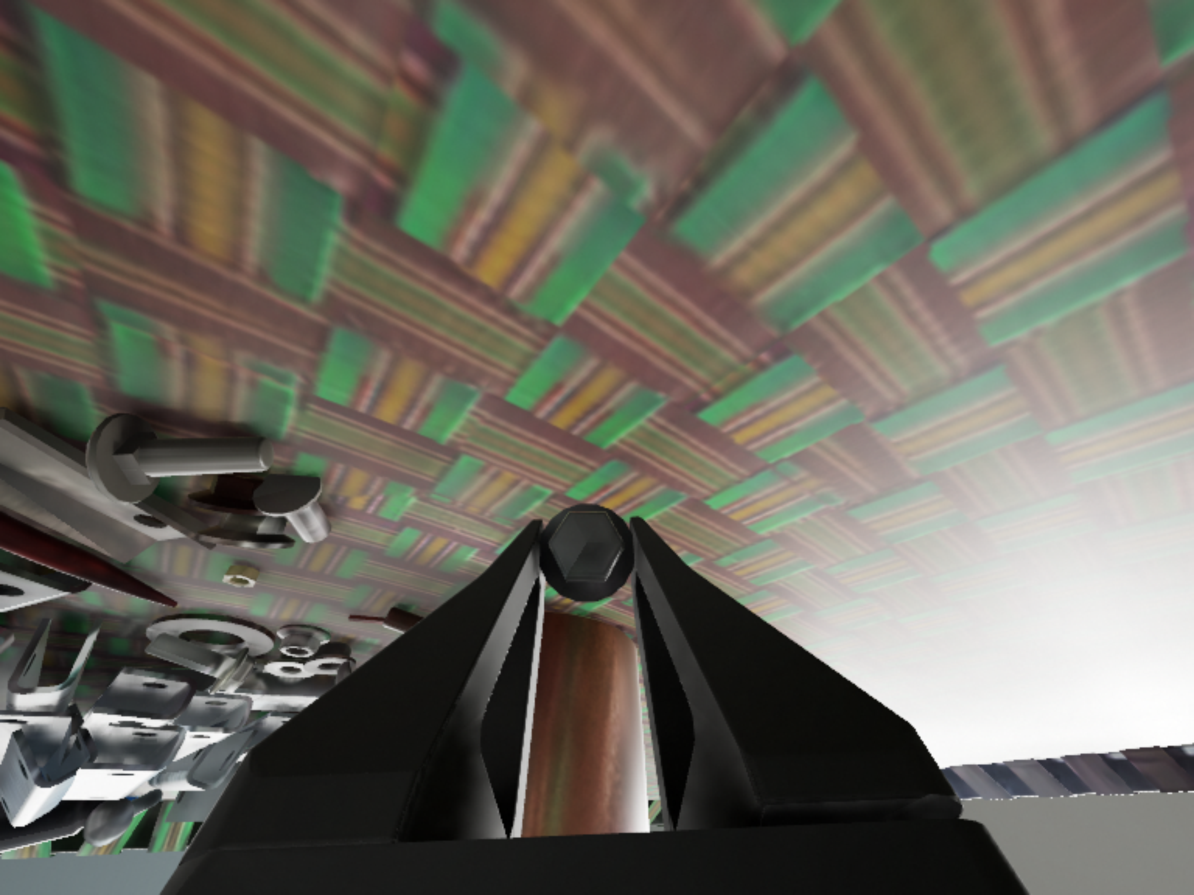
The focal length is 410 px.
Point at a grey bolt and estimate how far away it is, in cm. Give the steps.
Position in the image: (310, 525)
Opposite edges: (264, 478), (327, 519)
Size in the image = sqrt((327 - 264)^2 + (519 - 478)^2) = 75 px
Real size ≈ 2.5 cm
Distance = focal length * real size / size in the image = 410 * 2.5 / 75 = 13.7 cm
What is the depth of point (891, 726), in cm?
4.2
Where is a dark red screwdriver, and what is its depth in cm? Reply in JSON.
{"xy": [50, 549], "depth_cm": 14.8}
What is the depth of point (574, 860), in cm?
3.3
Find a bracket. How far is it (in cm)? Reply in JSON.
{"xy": [17, 763], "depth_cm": 19.5}
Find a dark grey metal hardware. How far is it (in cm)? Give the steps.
Position in the image: (574, 555)
Opposite edges: (586, 503), (586, 602)
Size in the image = 602 - 503 = 99 px
Real size ≈ 2.5 cm
Distance = focal length * real size / size in the image = 410 * 2.5 / 99 = 10.4 cm
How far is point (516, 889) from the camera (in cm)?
3.2
